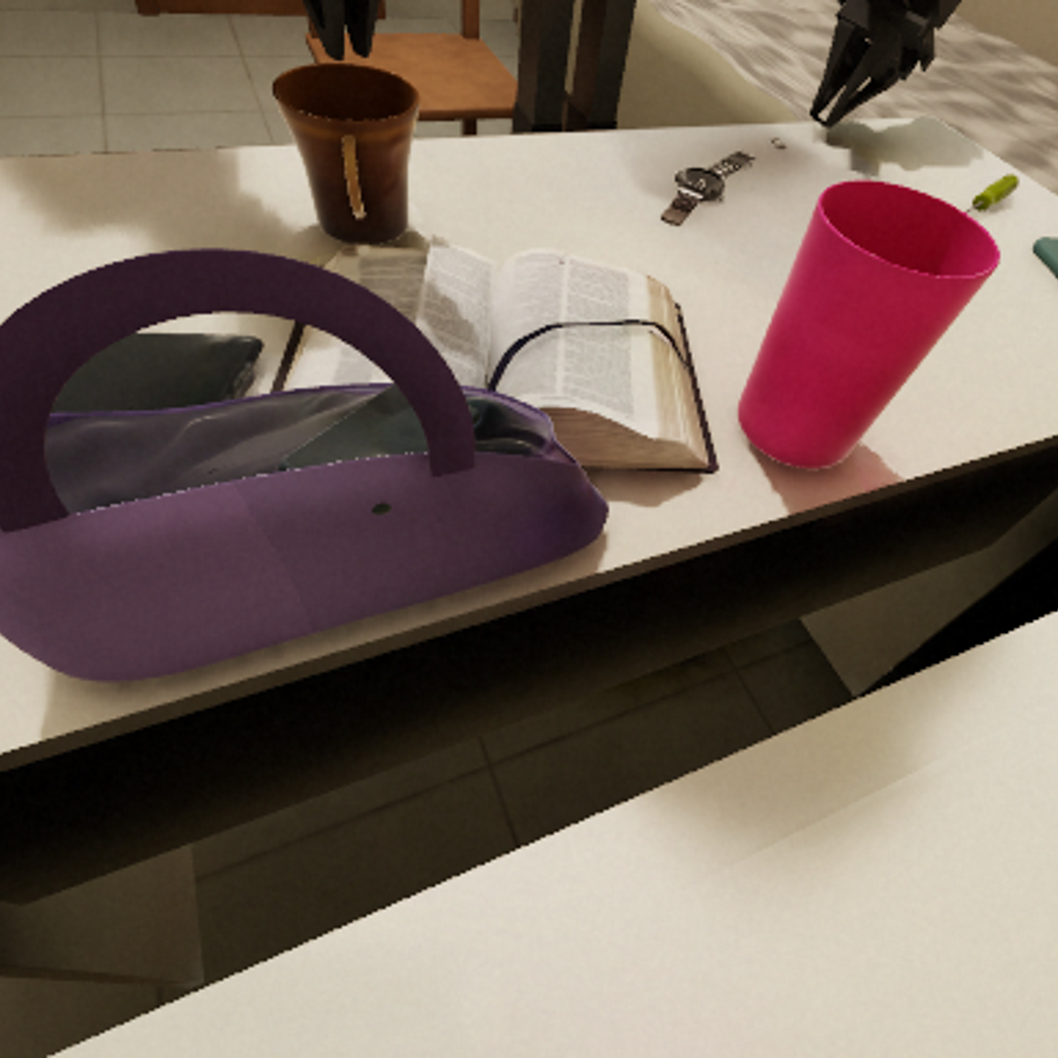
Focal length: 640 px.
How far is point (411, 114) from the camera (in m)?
0.41
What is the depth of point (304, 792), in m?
0.52
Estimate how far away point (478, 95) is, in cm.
132.8
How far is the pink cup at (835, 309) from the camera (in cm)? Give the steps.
Real size ~ 8.0 cm
Endpoints: (788, 272), (914, 371)
Size in pixels = sqrt((914 - 788)**2 + (371 - 272)**2) = 160 px
Distance from the camera = focal length * real size / size in pixels = 640 * 8.0 / 160 = 32.0 cm
